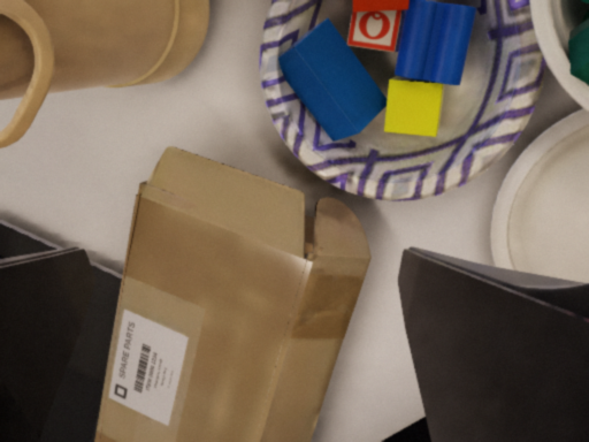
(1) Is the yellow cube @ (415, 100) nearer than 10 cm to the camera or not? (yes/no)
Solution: no
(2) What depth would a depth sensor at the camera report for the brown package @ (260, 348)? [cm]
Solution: ~37.8 cm
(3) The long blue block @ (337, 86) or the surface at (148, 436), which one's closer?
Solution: the long blue block @ (337, 86)
